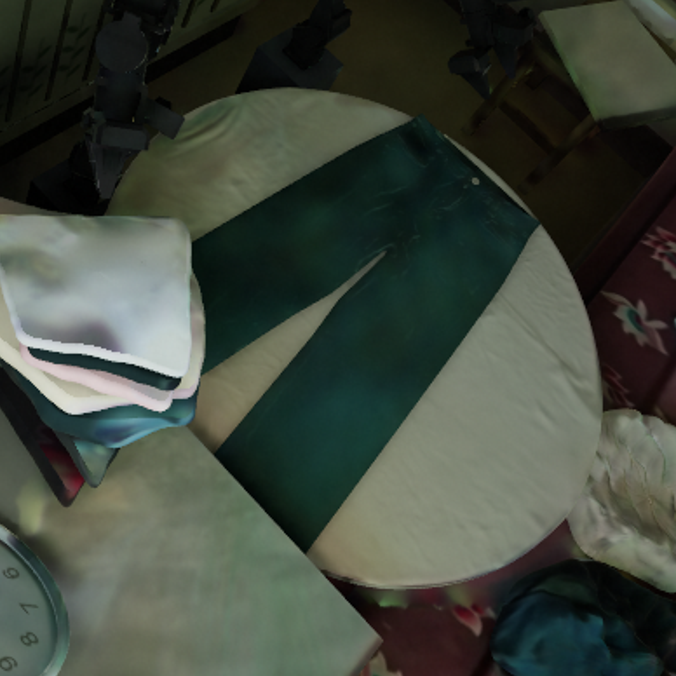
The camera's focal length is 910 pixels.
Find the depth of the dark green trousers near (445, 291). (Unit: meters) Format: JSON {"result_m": 1.75}
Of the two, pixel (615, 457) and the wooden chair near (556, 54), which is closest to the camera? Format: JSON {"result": "pixel (615, 457)"}
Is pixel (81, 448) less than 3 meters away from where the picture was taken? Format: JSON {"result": true}
